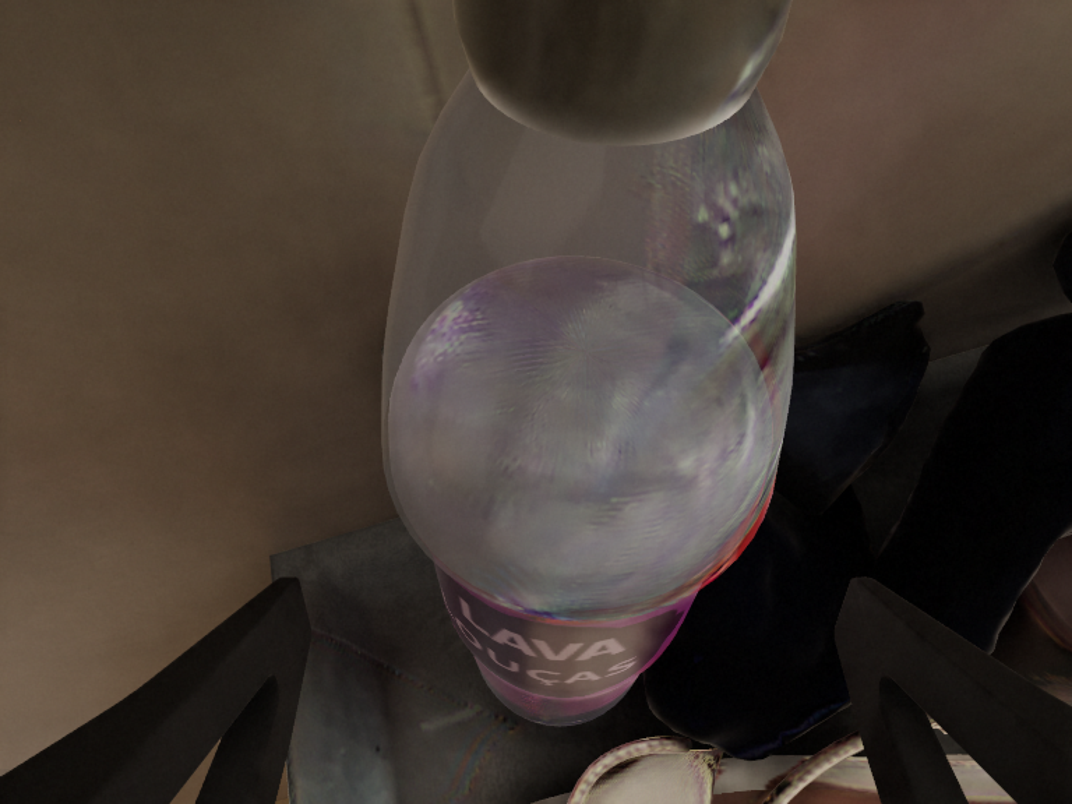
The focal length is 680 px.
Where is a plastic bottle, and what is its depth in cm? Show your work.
Location: (552, 511)
Edges: (382, 389), (787, 414)
Size in the image = sqrt((787 - 382)**2 + (414 - 389)**2) = 406 px
Actual size ~ 5.0 cm
Depth = focal length * actual size / size in the image = 680 * 5.0 / 406 = 8.4 cm
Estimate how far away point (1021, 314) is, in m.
0.229
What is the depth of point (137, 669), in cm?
31.4
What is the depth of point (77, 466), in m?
0.164
